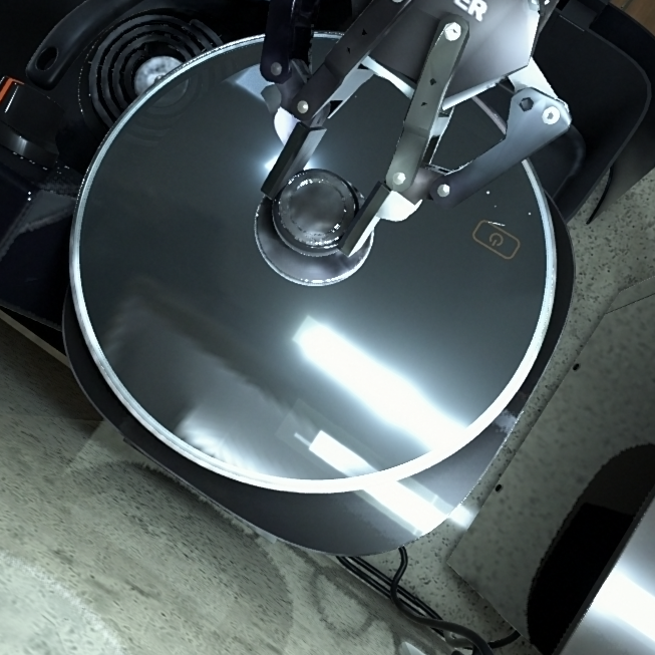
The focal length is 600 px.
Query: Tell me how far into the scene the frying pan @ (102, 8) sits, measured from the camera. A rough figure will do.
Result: approx. 0.52 meters
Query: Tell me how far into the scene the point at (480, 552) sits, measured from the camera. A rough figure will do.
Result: approx. 0.50 meters
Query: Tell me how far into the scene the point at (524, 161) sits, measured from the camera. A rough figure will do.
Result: approx. 0.34 meters
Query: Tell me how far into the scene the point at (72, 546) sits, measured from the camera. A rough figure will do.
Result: approx. 0.23 meters
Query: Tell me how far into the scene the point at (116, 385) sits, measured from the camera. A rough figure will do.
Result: approx. 0.30 meters
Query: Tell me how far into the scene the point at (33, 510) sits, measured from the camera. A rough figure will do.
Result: approx. 0.23 meters
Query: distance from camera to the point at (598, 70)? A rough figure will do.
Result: approx. 0.58 meters
